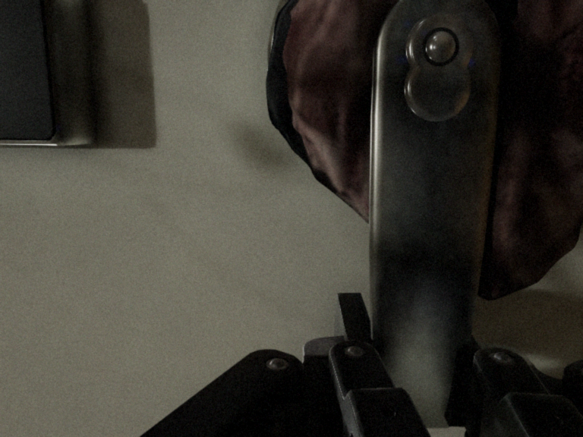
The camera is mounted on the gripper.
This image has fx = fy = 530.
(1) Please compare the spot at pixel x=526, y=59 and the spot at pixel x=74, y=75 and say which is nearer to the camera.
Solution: The spot at pixel x=526, y=59
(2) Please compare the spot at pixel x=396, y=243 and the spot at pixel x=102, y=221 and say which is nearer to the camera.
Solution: The spot at pixel x=396, y=243
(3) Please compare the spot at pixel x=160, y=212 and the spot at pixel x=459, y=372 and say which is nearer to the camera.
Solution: The spot at pixel x=459, y=372
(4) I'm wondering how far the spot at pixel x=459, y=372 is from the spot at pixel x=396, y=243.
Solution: 3.7 cm
